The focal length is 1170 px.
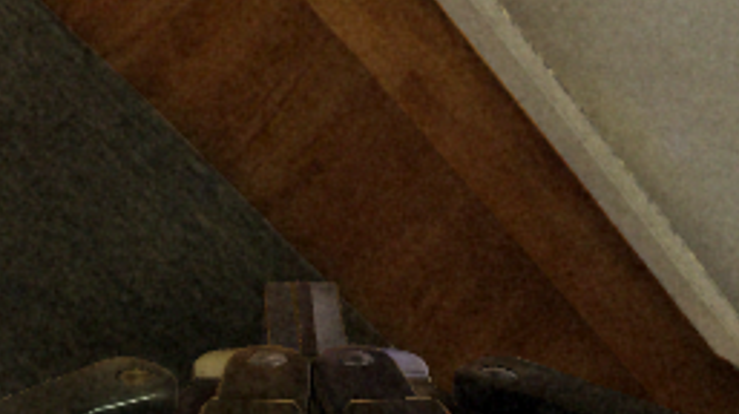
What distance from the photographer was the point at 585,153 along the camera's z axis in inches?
66.99

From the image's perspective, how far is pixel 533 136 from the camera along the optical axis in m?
1.750

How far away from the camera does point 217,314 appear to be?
1564 millimetres

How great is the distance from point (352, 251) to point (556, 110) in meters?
0.341

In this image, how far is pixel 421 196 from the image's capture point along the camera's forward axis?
1.681 m

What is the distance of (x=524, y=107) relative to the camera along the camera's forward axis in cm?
172.5

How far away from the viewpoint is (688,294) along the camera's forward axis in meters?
1.881

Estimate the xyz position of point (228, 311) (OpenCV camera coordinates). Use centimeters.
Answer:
(-19.0, 14.1, 157.1)

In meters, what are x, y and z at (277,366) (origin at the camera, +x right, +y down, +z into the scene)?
(-0.013, 0.022, 0.162)

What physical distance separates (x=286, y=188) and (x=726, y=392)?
0.937m

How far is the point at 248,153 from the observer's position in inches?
60.39

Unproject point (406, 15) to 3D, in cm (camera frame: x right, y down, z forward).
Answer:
(5.0, -26.0, 159.8)

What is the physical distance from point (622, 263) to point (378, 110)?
0.523 m

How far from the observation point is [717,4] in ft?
3.746

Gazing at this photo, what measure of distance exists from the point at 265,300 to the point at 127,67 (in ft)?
4.173

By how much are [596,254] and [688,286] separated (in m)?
0.142

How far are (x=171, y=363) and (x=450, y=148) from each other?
0.496m

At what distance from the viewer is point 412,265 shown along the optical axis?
5.588 ft
